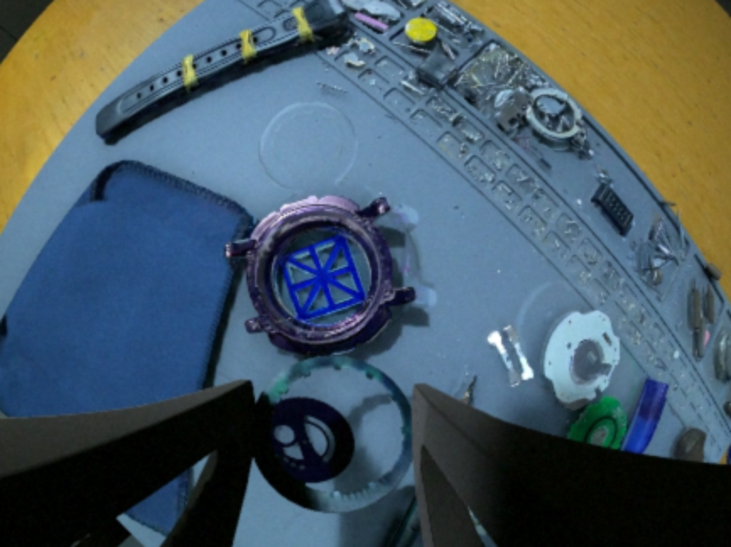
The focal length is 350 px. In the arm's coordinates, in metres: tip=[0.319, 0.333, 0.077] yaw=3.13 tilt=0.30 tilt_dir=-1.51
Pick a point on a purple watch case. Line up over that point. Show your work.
Purple watch case: pixel (333, 284)
Where the gripper would land: (346, 362)
Error right in the picture ≈ -0.004 m
Error up in the picture ≈ 0.029 m
Picture right, in the arm's axes = (cos(yaw), sin(yaw)) = (cos(3.13), sin(3.13)) = (-1.000, 0.012)
Picture up, in the arm's axes = (-sin(yaw), cos(yaw)) = (-0.012, -1.000)
Move = error right × picture right + error up × picture up = -0.004 × (-1.000, 0.012) + 0.029 × (-0.012, -1.000) = (0.004, -0.029) m
Goal = tip + move = (0.319, 0.333) + (0.004, -0.029) = (0.323, 0.304) m
Length of the move = √(0.004² + (-0.029)²) = 0.029 m
Lined up before the move (within 0.02 m)? 0.029 ≥ 0.02, so no
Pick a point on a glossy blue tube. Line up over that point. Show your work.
Glossy blue tube: pixel (642, 434)
Where the gripper would land: (346, 362)
Error right in the picture ≈ 0.128 m
Error up in the picture ≈ -0.045 m
Picture right, in the arm's axes = (cos(yaw), sin(yaw)) = (cos(3.13), sin(3.13)) = (-1.000, 0.012)
Picture up, in the arm's axes = (-sin(yaw), cos(yaw)) = (-0.012, -1.000)
Move = error right × picture right + error up × picture up = 0.128 × (-1.000, 0.012) + (-0.045) × (-0.012, -1.000) = (-0.127, 0.047) m
Goal = tip + move = (0.319, 0.333) + (-0.127, 0.047) = (0.192, 0.380) m
Length of the move = √((-0.127)² + 0.047²) = 0.135 m
Lined up before the move (within 0.02 m)? 0.135 ≥ 0.02, so no
